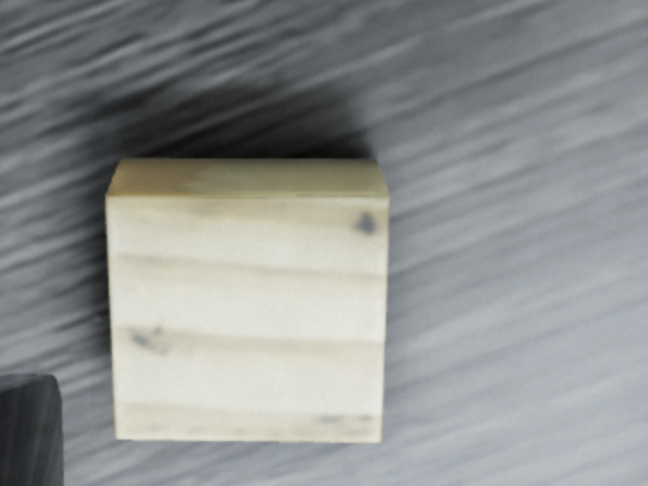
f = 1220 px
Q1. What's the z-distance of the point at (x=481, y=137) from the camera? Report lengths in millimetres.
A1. 140

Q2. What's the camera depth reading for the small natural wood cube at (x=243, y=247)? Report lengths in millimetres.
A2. 128

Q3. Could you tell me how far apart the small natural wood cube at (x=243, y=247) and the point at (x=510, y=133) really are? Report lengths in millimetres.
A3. 35

